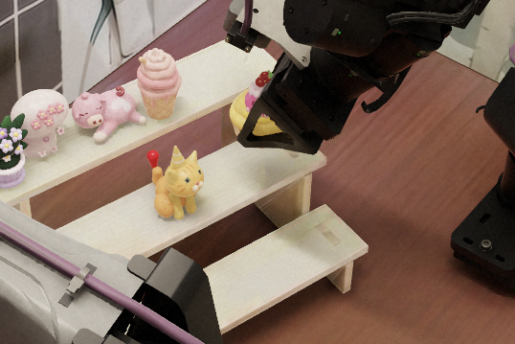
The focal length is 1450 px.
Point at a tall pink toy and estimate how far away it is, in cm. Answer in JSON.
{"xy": [150, 79], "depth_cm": 123.1}
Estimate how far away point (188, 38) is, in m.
1.607
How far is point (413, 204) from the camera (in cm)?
145.3
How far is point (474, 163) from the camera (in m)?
1.501
